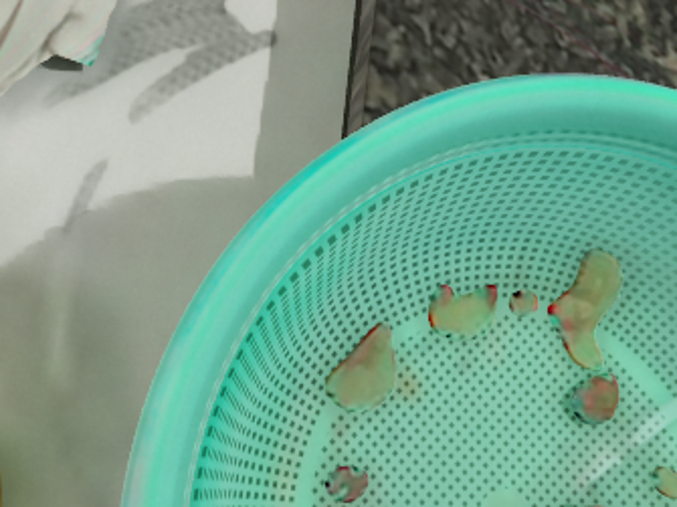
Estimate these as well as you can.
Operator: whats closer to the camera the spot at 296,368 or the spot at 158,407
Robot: The spot at 158,407 is closer to the camera.
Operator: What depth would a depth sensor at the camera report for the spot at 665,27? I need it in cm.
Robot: Roughly 41.0 cm from the viewpoint.
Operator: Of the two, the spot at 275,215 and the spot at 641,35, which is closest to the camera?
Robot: That would be the spot at 275,215.
